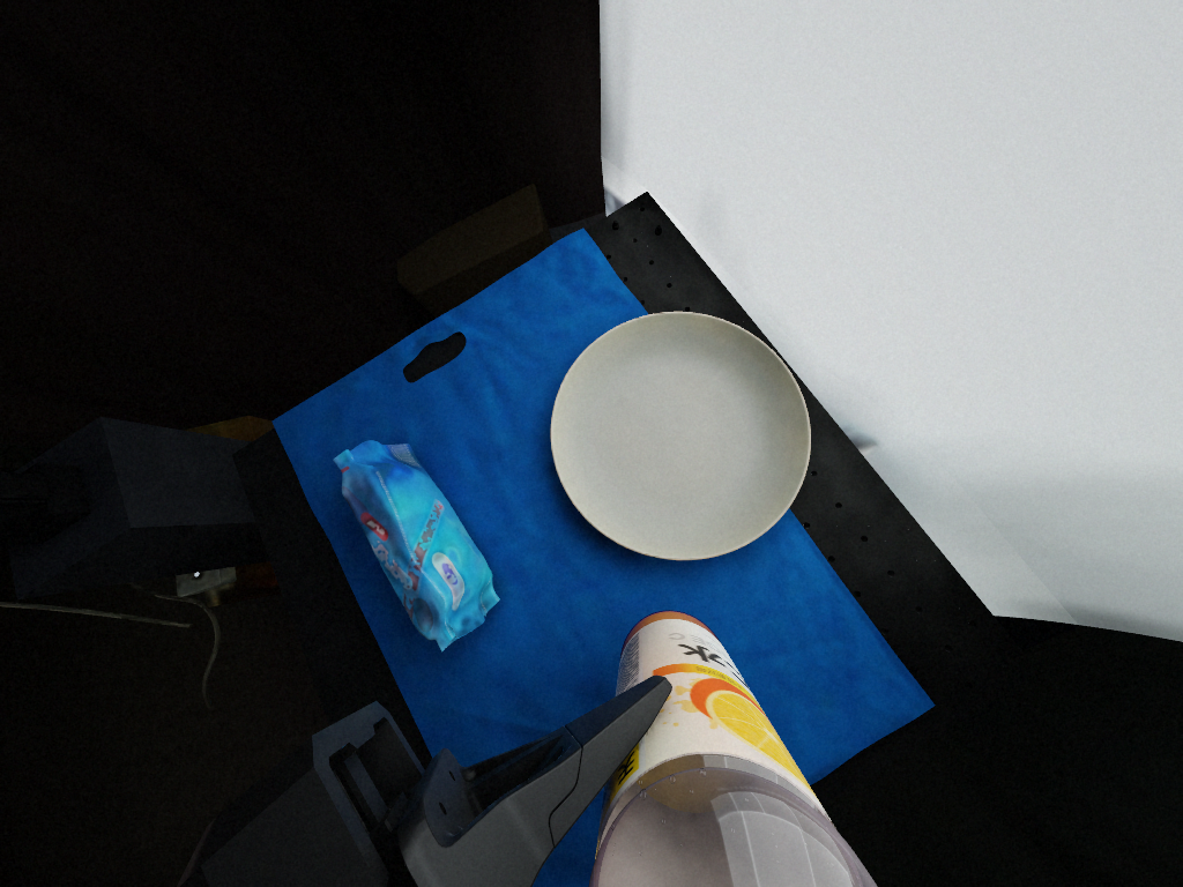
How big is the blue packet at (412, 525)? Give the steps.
True size: about 16.8 cm
Edge pixels: (365, 441), (471, 631)
Size in the image = sqrt((471 - 365)^2 + (631 - 441)^2) = 218 px
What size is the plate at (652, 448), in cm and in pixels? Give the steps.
True size: about 20.3 cm
Edge pixels: (551, 435), (810, 435)
Size in the image = 810 - 551 = 259 px
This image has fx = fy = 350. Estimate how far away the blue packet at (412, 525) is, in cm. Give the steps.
Distance from the camera = focal length * true size / size in the image = 350 * 16.8 / 218 = 27.0 cm
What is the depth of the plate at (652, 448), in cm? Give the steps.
Distance from the camera = focal length * true size / size in the image = 350 * 20.3 / 259 = 27.4 cm
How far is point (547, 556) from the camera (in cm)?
29.9
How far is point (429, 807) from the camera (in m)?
0.08
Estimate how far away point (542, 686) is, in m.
0.28
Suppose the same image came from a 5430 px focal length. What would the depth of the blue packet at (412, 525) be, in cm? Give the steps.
Distance from the camera = focal length * true size / size in the image = 5430 * 16.8 / 218 = 418.5 cm
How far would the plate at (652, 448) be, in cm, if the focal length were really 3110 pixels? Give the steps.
Distance from the camera = focal length * true size / size in the image = 3110 * 20.3 / 259 = 243.8 cm
